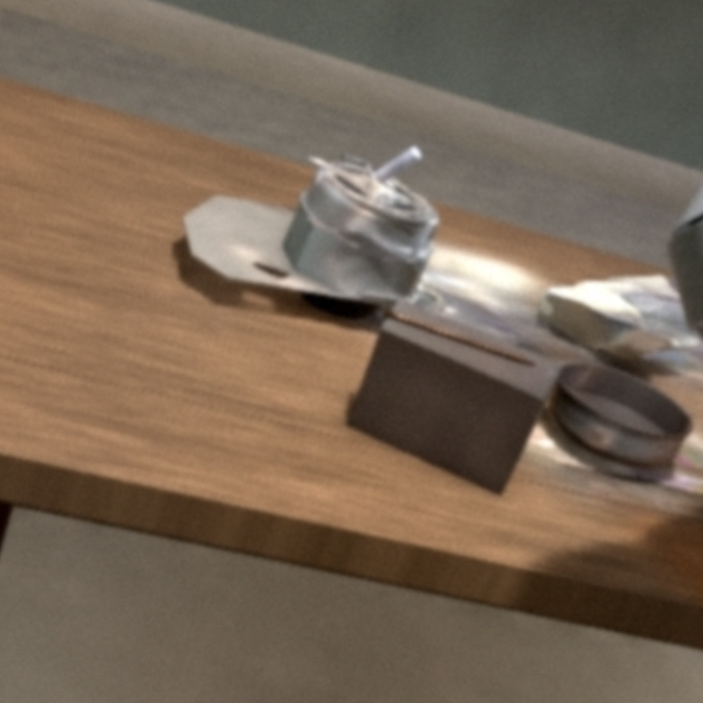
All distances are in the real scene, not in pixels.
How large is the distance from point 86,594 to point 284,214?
0.92 m

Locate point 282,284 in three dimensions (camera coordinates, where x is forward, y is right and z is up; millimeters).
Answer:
(1370, -62, 60)

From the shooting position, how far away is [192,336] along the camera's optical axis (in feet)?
4.23

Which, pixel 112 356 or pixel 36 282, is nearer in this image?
pixel 112 356

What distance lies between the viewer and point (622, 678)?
2.54 m

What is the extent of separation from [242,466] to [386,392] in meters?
0.16

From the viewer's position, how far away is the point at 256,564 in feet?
8.12

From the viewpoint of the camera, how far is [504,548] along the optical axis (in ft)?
3.72

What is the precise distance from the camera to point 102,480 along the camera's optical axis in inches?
40.65

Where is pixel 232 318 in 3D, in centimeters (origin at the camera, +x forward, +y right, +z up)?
(135.4, -10.6, 2.9)

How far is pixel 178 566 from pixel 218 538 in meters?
1.35

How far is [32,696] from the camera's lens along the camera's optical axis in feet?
6.54

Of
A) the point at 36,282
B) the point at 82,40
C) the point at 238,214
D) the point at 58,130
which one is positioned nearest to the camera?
the point at 36,282

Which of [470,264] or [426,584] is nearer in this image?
[426,584]

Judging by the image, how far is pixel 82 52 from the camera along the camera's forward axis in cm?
211.5

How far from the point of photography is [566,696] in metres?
2.43

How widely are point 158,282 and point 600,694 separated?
4.562 ft
